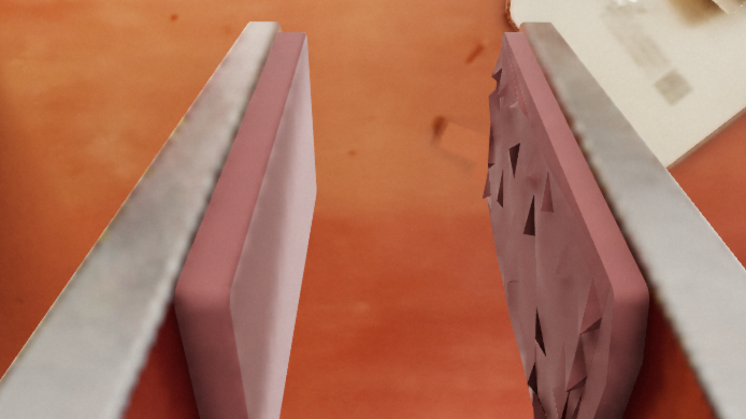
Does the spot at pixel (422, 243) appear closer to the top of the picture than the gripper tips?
no
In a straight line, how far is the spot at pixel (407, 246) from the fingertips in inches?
about 5.6 inches
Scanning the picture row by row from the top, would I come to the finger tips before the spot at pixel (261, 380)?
yes
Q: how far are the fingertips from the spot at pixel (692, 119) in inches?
about 6.3 inches
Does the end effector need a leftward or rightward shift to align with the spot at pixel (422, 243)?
right
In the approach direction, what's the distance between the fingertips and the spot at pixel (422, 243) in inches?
about 4.1 inches
